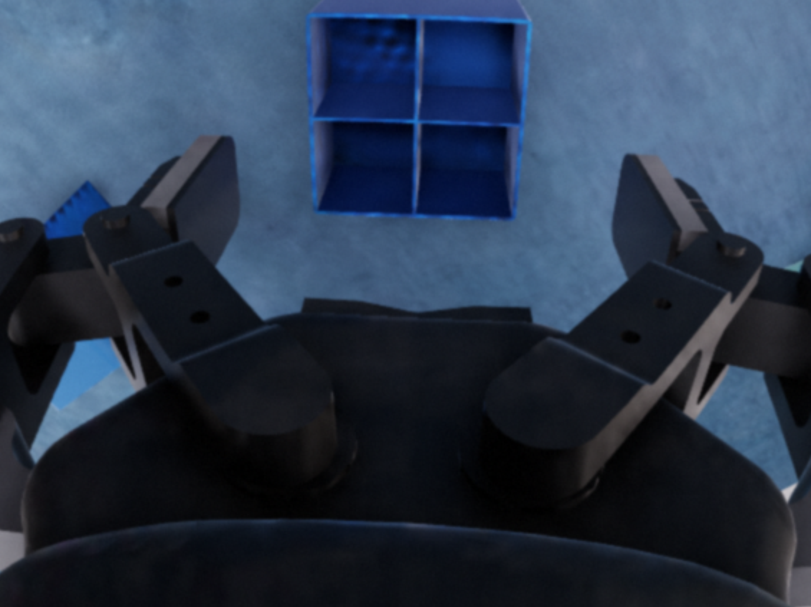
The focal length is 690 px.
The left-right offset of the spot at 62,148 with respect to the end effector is one hundred sixty-four millimetres left.
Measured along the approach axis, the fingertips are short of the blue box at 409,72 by eighty-three millimetres.
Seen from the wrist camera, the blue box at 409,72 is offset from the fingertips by eight millimetres left.
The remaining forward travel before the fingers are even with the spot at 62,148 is one hundred seven millimetres.
